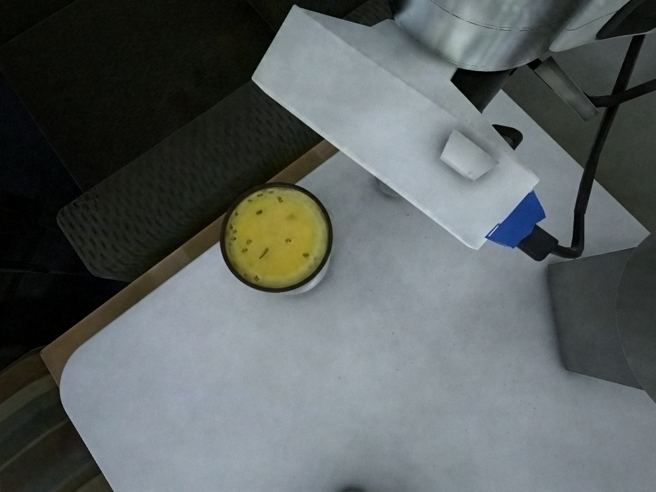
The distance from the camera to the dark candle jar located at x=278, y=254 is 0.26 m.
The surface at x=594, y=366 is at a depth of 0.29 m.
Of the surface at x=287, y=65 and the surface at x=151, y=357, the one with the larger depth is the surface at x=151, y=357.
In camera coordinates, the surface at x=4, y=474 has a depth of 0.36 m.
